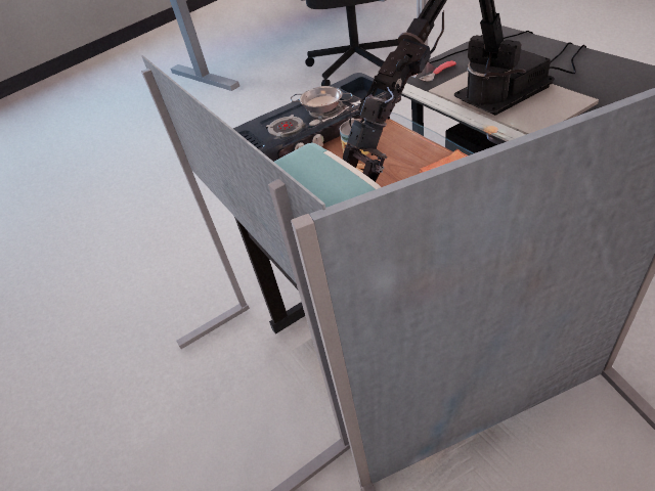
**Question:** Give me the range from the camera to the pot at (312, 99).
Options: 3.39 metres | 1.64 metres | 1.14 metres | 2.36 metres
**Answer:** 1.14 metres

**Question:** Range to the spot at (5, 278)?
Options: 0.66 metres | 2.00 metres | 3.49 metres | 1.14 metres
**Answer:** 2.00 metres

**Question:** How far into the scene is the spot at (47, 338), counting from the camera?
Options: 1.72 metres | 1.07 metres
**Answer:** 1.72 metres

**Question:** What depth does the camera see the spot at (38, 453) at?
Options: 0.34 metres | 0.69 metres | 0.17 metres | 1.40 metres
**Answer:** 1.40 metres

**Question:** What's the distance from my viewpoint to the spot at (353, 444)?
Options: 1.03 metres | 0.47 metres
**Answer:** 1.03 metres

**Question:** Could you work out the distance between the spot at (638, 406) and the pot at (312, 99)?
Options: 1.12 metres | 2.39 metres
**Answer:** 1.12 metres

